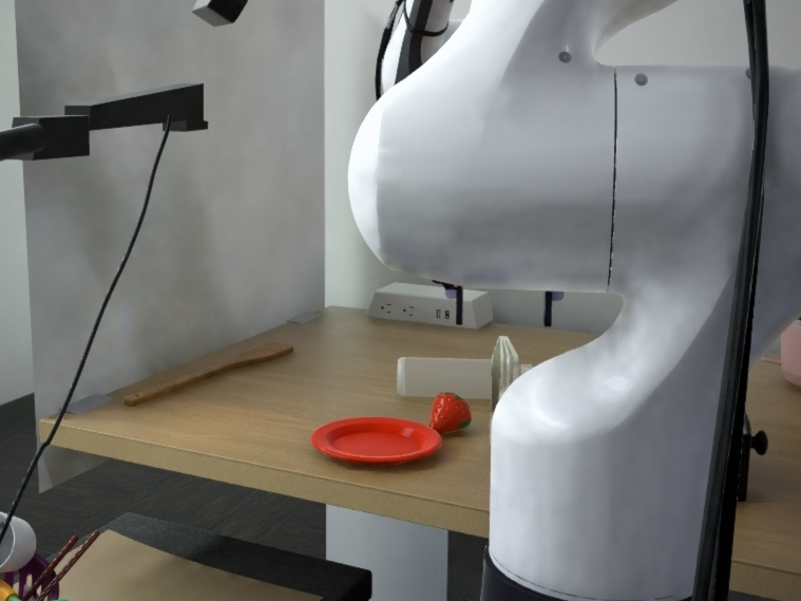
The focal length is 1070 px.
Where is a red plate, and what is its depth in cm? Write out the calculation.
Position in the image: (394, 443)
Opposite edges: (311, 441), (441, 441)
Span in pixels = 441 − 311 = 130 px
True span ≈ 13.6 cm
Distance = focal length × true span ÷ span in pixels = 1070 × 13.6 ÷ 130 = 111.9 cm
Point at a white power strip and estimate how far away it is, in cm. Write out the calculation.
Position in the image: (409, 304)
Opposite edges: (371, 299), (492, 311)
Span in pixels = √((492 − 371)² + (311 − 299)²) = 122 px
True span ≈ 19.6 cm
Distance = focal length × true span ÷ span in pixels = 1070 × 19.6 ÷ 122 = 171.9 cm
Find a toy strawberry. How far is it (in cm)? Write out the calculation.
Position in the image: (447, 408)
Opposite edges: (450, 392), (450, 432)
Span in pixels = 432 − 392 = 40 px
True span ≈ 4.4 cm
Distance = focal length × true span ÷ span in pixels = 1070 × 4.4 ÷ 40 = 117.7 cm
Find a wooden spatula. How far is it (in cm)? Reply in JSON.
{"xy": [139, 397], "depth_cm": 130.1}
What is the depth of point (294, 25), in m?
1.690
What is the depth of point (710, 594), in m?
0.425
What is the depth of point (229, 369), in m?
1.445
